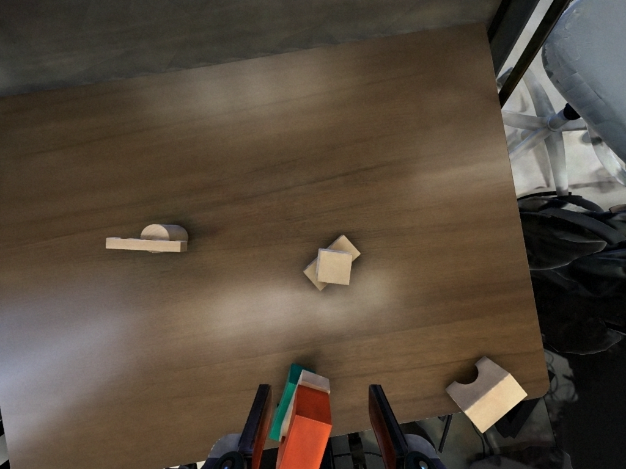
Question: How far away does the natural arch block at (500, 385) sit from the point where this was shot in cm? Round it.
Answer: 19 centimetres

Question: closer to camera: the green arch block at (280, 417) or the red building block at (317, 424)?
Answer: The red building block

Question: At what distance from the camera does point (509, 259) appear in cm? Round it.
Answer: 22 centimetres

Question: How far away does point (371, 91) sit from the point where this was shot in cm? Round it.
Answer: 22 centimetres

Question: What's the straight distance from the red building block at (317, 424) over to point (371, 91) in cm? Round it.
Answer: 33 centimetres

Question: Checking: how far is point (35, 309) from my camera right now in cm? Round it.
Answer: 22 centimetres

Question: Depth to point (92, 146), please. Answer in cm. Round it.
Answer: 22 centimetres

Question: how far is it the green arch block at (280, 417) to the natural arch block at (500, 385)
Answer in cm. Round it.
Answer: 23 centimetres

